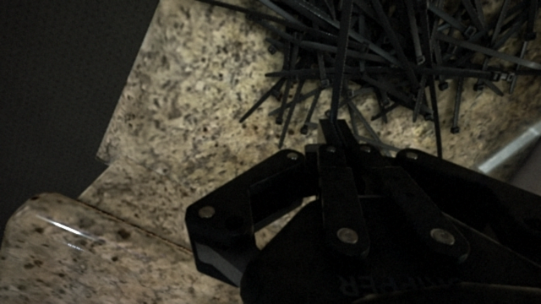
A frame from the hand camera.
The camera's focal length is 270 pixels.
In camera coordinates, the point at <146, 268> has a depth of 22.3 cm.
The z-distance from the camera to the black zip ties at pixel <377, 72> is 23.0 cm.
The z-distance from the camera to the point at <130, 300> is 24.3 cm.
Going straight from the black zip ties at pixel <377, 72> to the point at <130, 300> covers 29.9 cm.
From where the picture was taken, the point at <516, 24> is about 21.7 cm away.
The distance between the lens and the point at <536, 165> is 27.5 cm.
